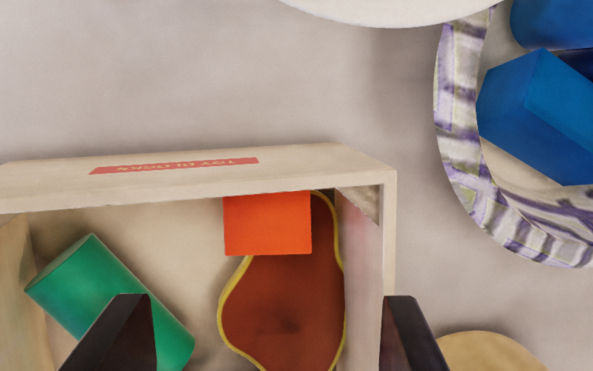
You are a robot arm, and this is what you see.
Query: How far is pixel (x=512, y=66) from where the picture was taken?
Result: 181 mm
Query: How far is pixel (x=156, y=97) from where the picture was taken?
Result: 175 mm
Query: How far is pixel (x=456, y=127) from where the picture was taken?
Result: 160 mm
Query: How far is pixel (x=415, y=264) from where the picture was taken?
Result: 214 mm
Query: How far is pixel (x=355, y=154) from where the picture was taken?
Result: 161 mm
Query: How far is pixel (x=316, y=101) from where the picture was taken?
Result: 187 mm
